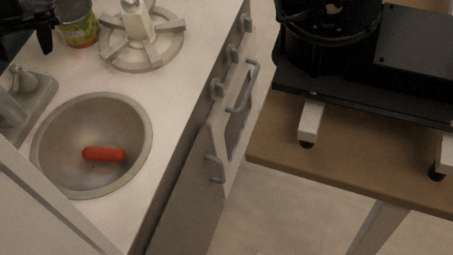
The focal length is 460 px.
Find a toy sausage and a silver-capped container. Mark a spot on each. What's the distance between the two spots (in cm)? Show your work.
Toy sausage: pixel (108, 155), depth ≈ 64.3 cm
Silver-capped container: pixel (131, 13), depth ≈ 64.9 cm
Offset across the image ≈ 20.2 cm
Depth offset = 64.9 - 64.3 = 0.6 cm
Straight-line distance = sqrt(offset across the image^2 + depth offset^2) = sqrt(20.2^2 + 0.6^2) = 20.2 cm
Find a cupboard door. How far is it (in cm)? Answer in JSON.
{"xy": [186, 228], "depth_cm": 75.1}
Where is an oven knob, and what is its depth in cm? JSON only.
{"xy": [218, 92], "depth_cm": 72.2}
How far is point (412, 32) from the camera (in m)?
0.47
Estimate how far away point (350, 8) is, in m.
0.43
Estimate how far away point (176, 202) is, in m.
0.66
